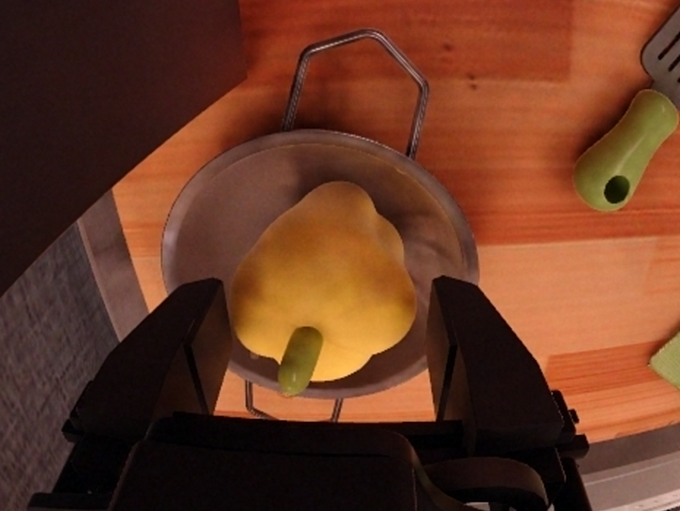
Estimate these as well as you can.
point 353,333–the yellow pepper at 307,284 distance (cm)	1.7
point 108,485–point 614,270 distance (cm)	18.6
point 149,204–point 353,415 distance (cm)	13.5
